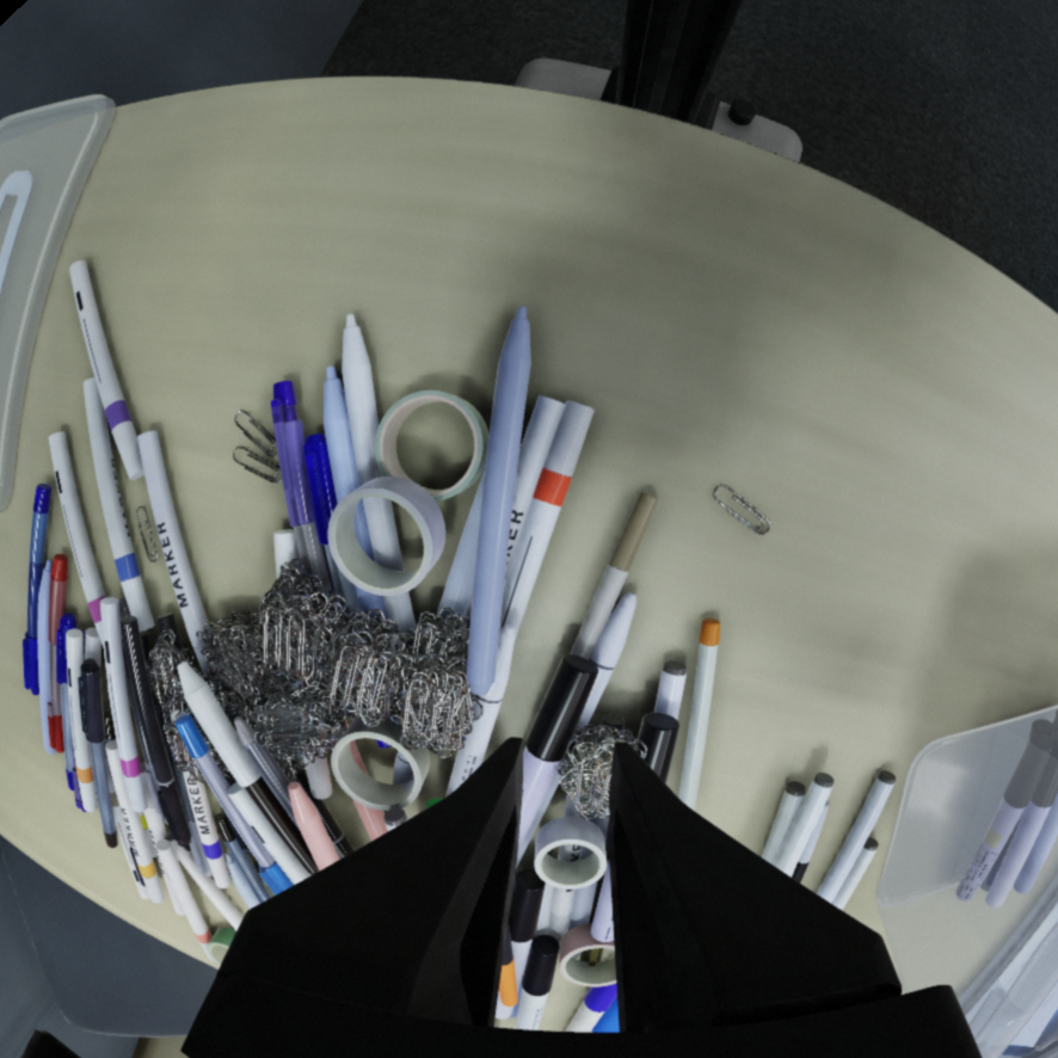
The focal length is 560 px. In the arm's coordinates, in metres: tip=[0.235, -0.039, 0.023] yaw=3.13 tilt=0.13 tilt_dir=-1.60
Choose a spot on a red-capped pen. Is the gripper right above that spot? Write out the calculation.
Red-capped pen: pixel (53, 711)
Spot straight below the gripper: (571, 601)
Gap right in the picture ≈ -0.334 m
Gap up in the picture ≈ -0.091 m
Picture right, in the arm's axes = (cos(yaw), sin(yaw)) = (cos(3.13), sin(3.13)) = (-1.000, 0.012)
Picture up, in the arm's axes = (-sin(yaw), cos(yaw)) = (-0.012, -1.000)
Move = gap right × picture right + gap up × picture up = -0.334 × (-1.000, 0.012) + (-0.091) × (-0.012, -1.000) = (0.335, 0.087) m
Goal = tip + move = (0.235, -0.039) + (0.335, 0.087) = (0.570, 0.048) m
Distance to move = √(0.335² + 0.087²) = 0.346 m
Lined up (within 0.02 m)? 0.346 ≥ 0.02, so no
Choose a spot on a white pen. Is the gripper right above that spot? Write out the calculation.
White pen: pixel (363, 455)
Spot straight below the gripper: (571, 601)
Gap right in the picture ≈ -0.086 m
Gap up in the picture ≈ 0.059 m
Picture right, in the arm's axes = (cos(yaw), sin(yaw)) = (cos(3.13), sin(3.13)) = (-1.000, 0.012)
Picture up, in the arm's axes = (-sin(yaw), cos(yaw)) = (-0.012, -1.000)
Move = gap right × picture right + gap up × picture up = -0.086 × (-1.000, 0.012) + 0.059 × (-0.012, -1.000) = (0.085, -0.060) m
Goal = tip + move = (0.235, -0.039) + (0.085, -0.060) = (0.320, -0.099) m
Distance to move = √(0.085² + (-0.060)²) = 0.104 m
Lined up (within 0.02 m)? 0.104 ≥ 0.02, so no
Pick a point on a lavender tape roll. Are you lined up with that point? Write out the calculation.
Lavender tape roll: pixel (343, 530)
Spot straight below the gripper: (571, 601)
Gap right in the picture ≈ -0.089 m
Gap up in the picture ≈ 0.031 m
Picture right, in the arm's axes = (cos(yaw), sin(yaw)) = (cos(3.13), sin(3.13)) = (-1.000, 0.012)
Picture up, in the arm's axes = (-sin(yaw), cos(yaw)) = (-0.012, -1.000)
Move = gap right × picture right + gap up × picture up = -0.089 × (-1.000, 0.012) + 0.031 × (-0.012, -1.000) = (0.089, -0.032) m
Goal = tip + move = (0.235, -0.039) + (0.089, -0.032) = (0.324, -0.071) m
Distance to move = √(0.089² + (-0.032)²) = 0.095 m
Lined up (within 0.02 m)? 0.095 ≥ 0.02, so no
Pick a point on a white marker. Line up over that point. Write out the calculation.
White marker: pixel (103, 453)
Spot straight below the gripper: (571, 601)
Gap right in the picture ≈ -0.241 m
Gap up in the picture ≈ 0.067 m
Picture right, in the arm's axes = (cos(yaw), sin(yaw)) = (cos(3.13), sin(3.13)) = (-1.000, 0.012)
Picture up, in the arm's axes = (-sin(yaw), cos(yaw)) = (-0.012, -1.000)
Move = gap right × picture right + gap up × picture up = -0.241 × (-1.000, 0.012) + 0.067 × (-0.012, -1.000) = (0.240, -0.070) m
Goal = tip + move = (0.235, -0.039) + (0.240, -0.070) = (0.475, -0.109) m
Distance to move = √(0.240² + (-0.070)²) = 0.250 m
Lined up before the move (within 0.02 m)? 0.250 ≥ 0.02, so no
